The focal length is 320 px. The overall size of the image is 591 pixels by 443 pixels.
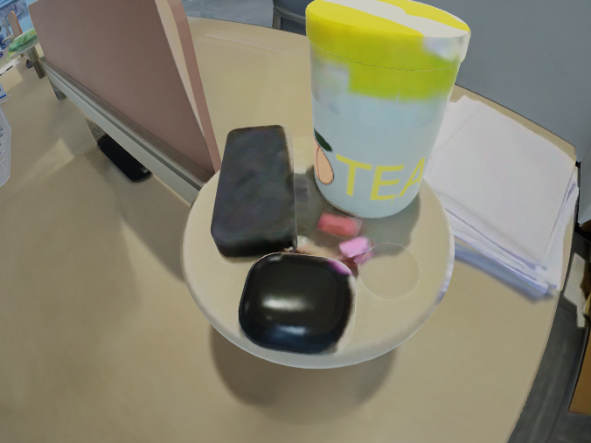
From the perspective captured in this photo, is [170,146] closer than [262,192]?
No

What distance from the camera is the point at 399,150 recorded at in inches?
6.15

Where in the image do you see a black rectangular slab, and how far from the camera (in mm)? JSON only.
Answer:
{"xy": [253, 152], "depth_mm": 218}

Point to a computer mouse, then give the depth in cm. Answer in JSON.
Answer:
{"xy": [308, 324], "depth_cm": 14.0}

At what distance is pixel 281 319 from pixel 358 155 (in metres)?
0.093

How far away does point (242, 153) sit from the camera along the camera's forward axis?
218 mm

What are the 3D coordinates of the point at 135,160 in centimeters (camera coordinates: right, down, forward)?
(-28.0, -10.5, 49.8)

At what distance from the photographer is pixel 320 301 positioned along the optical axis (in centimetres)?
14.7

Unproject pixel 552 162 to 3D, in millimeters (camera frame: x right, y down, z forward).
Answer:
(436, -99, 406)

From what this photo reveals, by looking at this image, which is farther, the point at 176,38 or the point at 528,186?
the point at 528,186

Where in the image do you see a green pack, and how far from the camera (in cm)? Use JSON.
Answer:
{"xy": [19, 41], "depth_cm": 71.2}

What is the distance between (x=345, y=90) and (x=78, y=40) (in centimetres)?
39.8

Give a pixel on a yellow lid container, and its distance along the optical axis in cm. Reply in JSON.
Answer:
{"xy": [350, 109], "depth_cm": 14.4}

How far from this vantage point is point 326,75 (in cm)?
14.0

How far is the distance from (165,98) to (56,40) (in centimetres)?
44.1

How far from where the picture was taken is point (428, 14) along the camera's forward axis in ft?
0.425

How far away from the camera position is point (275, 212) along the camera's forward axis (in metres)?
0.183

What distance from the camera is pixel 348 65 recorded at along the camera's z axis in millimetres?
126

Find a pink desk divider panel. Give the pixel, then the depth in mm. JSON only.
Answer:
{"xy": [110, 18], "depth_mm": 205}

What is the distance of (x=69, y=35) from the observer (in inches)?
12.59

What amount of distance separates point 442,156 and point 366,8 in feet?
1.106

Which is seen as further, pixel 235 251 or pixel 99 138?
pixel 99 138
